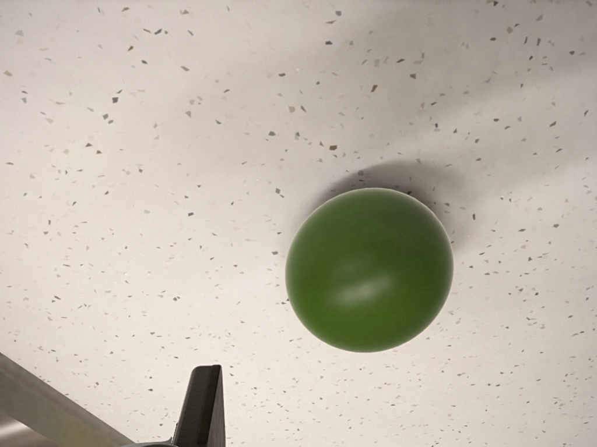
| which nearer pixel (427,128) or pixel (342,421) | pixel (427,128) |
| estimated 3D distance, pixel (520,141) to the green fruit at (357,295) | 8.5 centimeters |
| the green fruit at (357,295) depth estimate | 23.2 centimeters |
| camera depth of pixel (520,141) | 25.6 centimeters |
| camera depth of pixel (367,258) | 23.1 centimeters |
